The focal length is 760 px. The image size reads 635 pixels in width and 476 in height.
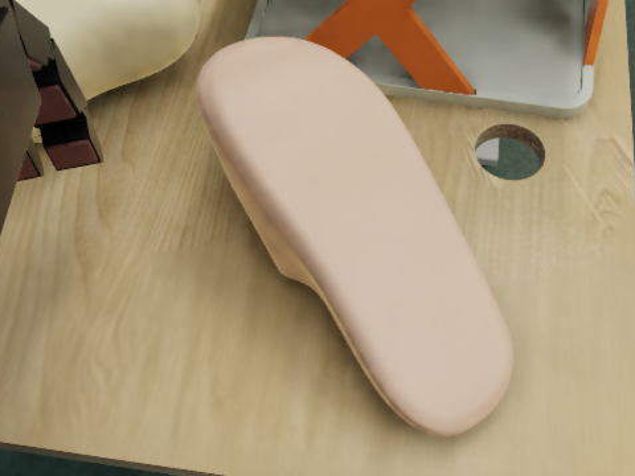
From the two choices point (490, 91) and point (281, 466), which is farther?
point (490, 91)

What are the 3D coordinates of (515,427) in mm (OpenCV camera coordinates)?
(114, 110, 439)

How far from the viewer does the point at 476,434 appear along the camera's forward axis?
17.22 inches

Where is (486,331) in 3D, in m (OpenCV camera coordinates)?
(0.096, 0.053, 0.431)

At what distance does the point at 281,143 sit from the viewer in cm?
42.3

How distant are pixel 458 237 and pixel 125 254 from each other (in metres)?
0.218

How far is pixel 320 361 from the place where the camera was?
0.463 meters

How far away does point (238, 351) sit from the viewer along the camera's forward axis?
1.536 ft

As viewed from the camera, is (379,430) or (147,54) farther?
(147,54)

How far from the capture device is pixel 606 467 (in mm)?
425

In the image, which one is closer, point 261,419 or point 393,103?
point 261,419

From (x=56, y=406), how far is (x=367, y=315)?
19.5 centimetres

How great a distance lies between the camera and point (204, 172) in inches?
21.12

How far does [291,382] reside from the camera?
45.7 cm

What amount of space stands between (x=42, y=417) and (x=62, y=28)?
0.239m

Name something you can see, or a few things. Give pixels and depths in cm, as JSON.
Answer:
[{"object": "pink slipper", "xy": [348, 243], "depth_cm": 41.8}]

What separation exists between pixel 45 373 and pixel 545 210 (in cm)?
33.6

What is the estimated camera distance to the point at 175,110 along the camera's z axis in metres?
0.565
